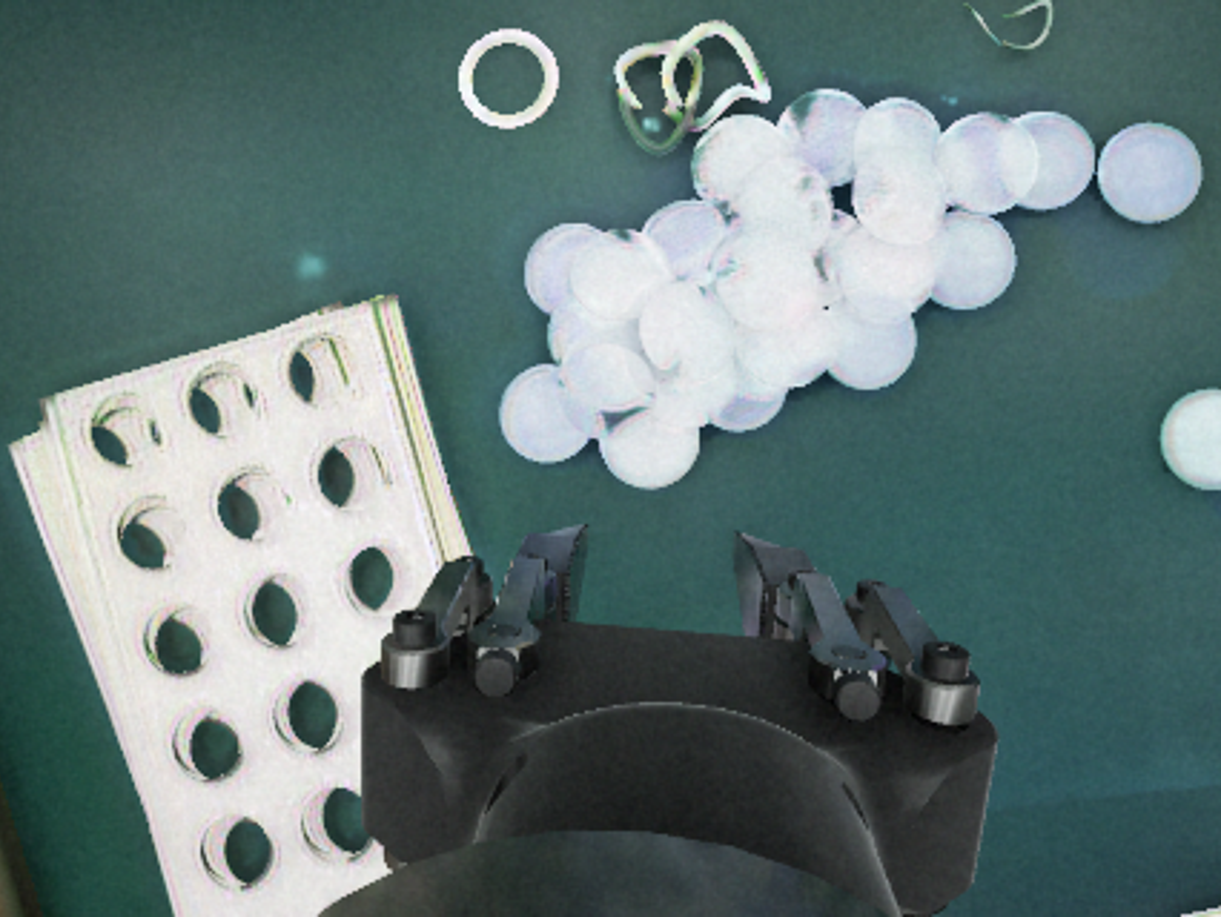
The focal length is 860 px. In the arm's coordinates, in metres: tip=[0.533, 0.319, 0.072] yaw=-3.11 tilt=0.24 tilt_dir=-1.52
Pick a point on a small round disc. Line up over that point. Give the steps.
Small round disc: pixel (1205, 457)
Going straight down, the gripper lands at: (657, 531)
Error right in the picture ≈ 0.170 m
Error up in the picture ≈ 0.034 m
Picture right, in the arm's axes = (cos(yaw), sin(yaw)) = (cos(-3.11), sin(-3.11)) = (-1.000, -0.032)
Picture up, in the arm's axes = (-sin(yaw), cos(yaw)) = (0.032, -1.000)
Move = error right × picture right + error up × picture up = 0.170 × (-1.000, -0.032) + 0.034 × (0.032, -1.000) = (-0.169, -0.039) m
New position = tip + move = (0.533, 0.319) + (-0.169, -0.039) = (0.364, 0.280) m
Length of the move = √((-0.169)² + (-0.039)²) = 0.173 m
Lined up before moving (within 0.02 m)? 0.173 ≥ 0.02, so no
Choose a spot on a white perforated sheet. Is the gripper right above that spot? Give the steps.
White perforated sheet: pixel (202, 457)
Going straight down, the gripper lands at: (657, 531)
Error right in the picture ≈ -0.151 m
Error up in the picture ≈ 0.016 m
Picture right, in the arm's axes = (cos(yaw), sin(yaw)) = (cos(-3.11), sin(-3.11)) = (-1.000, -0.032)
Picture up, in the arm's axes = (-sin(yaw), cos(yaw)) = (0.032, -1.000)
Move = error right × picture right + error up × picture up = -0.151 × (-1.000, -0.032) + 0.016 × (0.032, -1.000) = (0.152, -0.011) m
New position = tip + move = (0.533, 0.319) + (0.152, -0.011) = (0.685, 0.308) m
Length of the move = √(0.152² + (-0.011)²) = 0.152 m
Lined up (within 0.02 m)? 0.152 ≥ 0.02, so no
